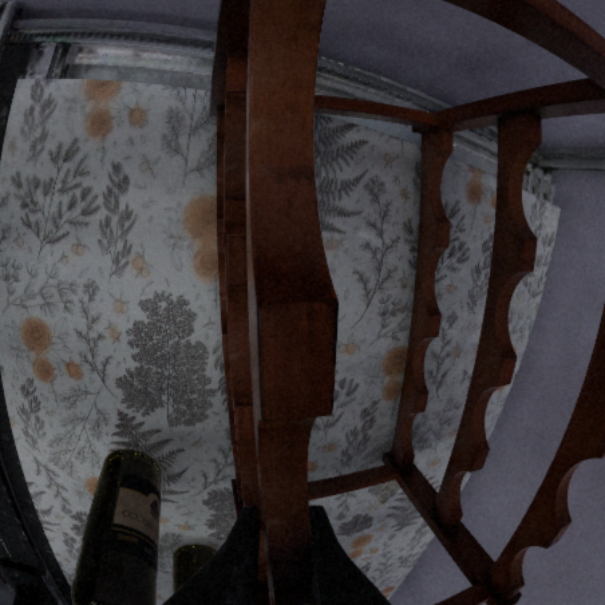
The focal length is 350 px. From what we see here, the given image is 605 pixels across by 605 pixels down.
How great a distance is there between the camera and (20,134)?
0.767ft

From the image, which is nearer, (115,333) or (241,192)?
(241,192)

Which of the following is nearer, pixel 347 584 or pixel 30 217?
pixel 347 584

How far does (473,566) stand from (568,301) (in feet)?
1.228

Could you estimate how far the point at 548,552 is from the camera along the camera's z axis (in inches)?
13.56

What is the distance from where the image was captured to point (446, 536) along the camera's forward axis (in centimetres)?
30.1

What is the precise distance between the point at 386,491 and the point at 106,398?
16.30 inches

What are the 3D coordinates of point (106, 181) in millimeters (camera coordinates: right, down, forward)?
(-178, -109, 273)

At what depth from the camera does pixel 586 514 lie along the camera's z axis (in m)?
0.308

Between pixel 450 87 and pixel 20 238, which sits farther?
pixel 450 87

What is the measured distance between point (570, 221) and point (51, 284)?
0.664 m

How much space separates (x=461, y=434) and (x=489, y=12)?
33.0 centimetres

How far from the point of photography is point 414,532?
0.545 m

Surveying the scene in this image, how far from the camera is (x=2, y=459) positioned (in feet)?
1.065

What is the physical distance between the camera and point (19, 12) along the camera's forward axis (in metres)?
0.196

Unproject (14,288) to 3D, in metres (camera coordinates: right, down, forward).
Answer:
(-0.291, -0.010, 0.273)

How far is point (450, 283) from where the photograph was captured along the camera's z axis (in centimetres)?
39.6
